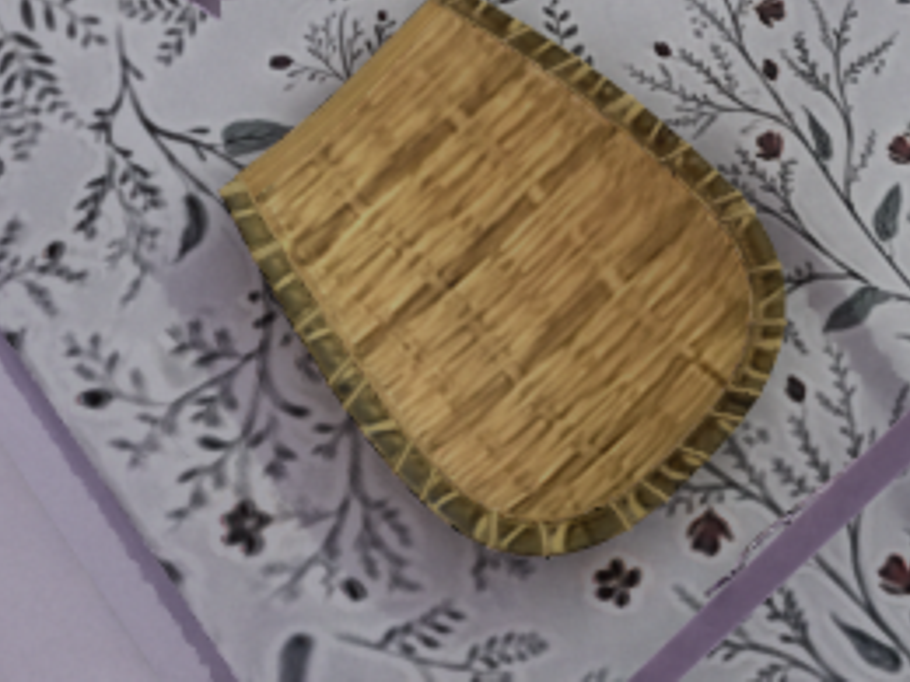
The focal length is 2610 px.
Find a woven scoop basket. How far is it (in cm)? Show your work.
Pixel: (523, 232)
Endpoints: (340, 88), (694, 471)
Span in pixels = √((694 - 340)² + (471 - 88)²) = 522 px
True span ≈ 20.4 cm
Distance = focal length × true span / span in pixels = 2610 × 20.4 / 522 = 102.0 cm
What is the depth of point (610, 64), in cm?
104.6
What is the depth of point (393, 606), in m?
0.99
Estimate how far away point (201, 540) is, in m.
1.00
